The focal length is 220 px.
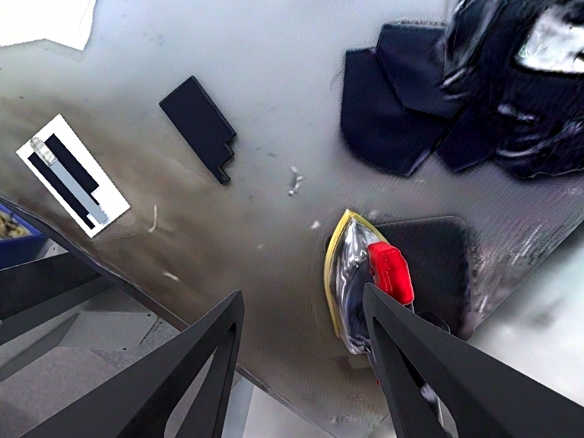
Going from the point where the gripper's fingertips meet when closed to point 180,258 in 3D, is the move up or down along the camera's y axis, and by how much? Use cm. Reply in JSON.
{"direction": "down", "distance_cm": 2.3}

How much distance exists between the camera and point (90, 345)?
0.800 m

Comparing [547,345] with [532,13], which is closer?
[532,13]

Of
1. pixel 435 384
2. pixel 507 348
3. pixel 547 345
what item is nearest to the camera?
pixel 435 384

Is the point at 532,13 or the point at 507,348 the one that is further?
the point at 507,348

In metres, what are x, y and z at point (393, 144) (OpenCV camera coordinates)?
(0.139, -0.102, 0.303)

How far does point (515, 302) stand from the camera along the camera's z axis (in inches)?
14.93

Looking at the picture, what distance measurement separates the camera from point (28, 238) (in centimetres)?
110.4

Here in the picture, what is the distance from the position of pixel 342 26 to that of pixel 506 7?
172 mm

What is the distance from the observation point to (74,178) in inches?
12.76

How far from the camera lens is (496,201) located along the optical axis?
12.43 inches

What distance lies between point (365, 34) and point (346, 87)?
72 mm

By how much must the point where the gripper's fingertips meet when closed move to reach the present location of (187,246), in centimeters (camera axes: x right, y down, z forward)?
(-16.4, 0.4, 22.8)

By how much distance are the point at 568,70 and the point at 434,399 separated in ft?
1.188

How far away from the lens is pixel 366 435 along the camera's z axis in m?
0.374

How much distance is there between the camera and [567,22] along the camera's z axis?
224 millimetres

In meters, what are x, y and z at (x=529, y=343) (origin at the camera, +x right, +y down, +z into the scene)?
(0.353, 0.185, 0.329)

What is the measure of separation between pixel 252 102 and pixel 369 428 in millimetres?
548

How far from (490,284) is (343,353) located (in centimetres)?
24.6

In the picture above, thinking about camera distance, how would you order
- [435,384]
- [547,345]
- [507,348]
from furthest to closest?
[507,348]
[547,345]
[435,384]

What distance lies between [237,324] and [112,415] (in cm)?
5.9

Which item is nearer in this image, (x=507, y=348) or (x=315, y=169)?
(x=315, y=169)

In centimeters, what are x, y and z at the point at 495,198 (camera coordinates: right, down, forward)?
(28.9, -2.9, 31.5)

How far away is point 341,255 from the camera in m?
0.294

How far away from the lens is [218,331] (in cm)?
8.0

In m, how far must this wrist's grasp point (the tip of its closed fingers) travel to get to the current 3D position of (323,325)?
0.275

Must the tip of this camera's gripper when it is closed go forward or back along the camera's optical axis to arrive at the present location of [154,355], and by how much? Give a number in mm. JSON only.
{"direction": "back", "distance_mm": 49}
